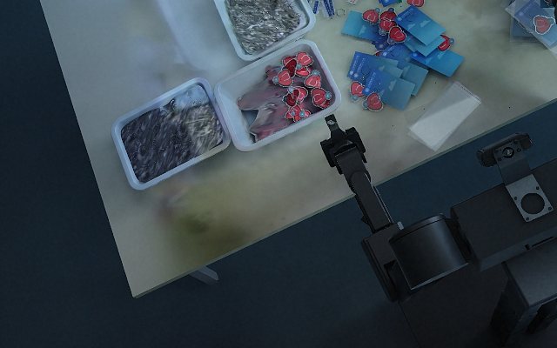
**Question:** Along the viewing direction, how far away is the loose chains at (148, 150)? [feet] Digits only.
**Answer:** 6.6

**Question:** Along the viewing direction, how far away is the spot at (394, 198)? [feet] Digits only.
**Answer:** 8.6

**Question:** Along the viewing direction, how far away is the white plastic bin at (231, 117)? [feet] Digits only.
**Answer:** 6.5

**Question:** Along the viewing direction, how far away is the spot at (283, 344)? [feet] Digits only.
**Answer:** 8.4

